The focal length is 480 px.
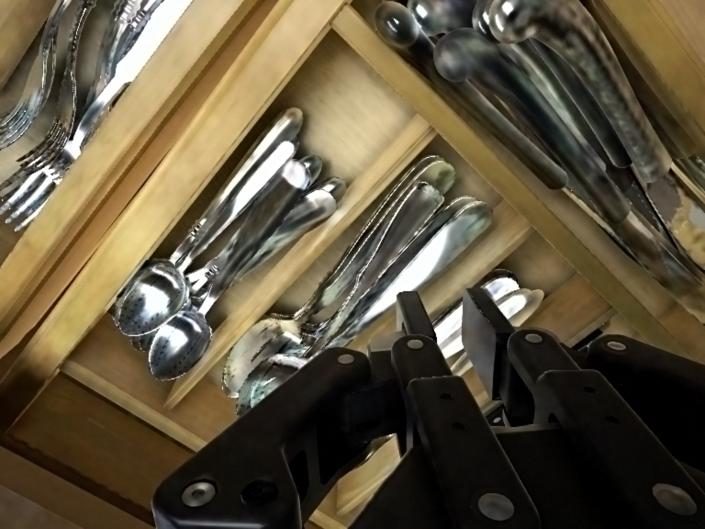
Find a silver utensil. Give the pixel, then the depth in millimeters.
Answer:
(448,250), 258 millimeters

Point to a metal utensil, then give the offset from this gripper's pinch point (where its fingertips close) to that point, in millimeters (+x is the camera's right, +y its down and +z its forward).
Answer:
[541,24], offset (35, -101, -2)

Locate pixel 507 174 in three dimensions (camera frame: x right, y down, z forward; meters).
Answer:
(0.069, -0.040, 0.214)

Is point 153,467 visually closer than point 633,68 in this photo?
No

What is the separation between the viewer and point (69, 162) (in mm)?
248

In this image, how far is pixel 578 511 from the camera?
0.243 ft

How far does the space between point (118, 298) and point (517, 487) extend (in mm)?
254

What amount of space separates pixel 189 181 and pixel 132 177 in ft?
0.14

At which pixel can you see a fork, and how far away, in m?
(65, 127), 0.238 m

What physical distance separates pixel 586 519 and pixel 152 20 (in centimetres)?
24.7

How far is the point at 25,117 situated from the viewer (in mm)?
236

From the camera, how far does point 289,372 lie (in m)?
0.29

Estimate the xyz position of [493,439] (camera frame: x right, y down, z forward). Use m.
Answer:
(0.024, 0.029, 0.081)

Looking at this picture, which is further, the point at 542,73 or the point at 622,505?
the point at 542,73

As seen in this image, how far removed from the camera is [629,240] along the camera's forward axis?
228 millimetres

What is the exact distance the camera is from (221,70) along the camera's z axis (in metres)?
0.23

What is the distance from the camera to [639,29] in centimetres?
18.6

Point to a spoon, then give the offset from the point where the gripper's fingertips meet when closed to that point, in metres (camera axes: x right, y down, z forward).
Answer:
(281,365), offset (-0.073, 0.043, 0.121)

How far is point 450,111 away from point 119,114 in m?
0.14

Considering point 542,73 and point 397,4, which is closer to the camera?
point 397,4

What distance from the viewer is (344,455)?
0.12 m
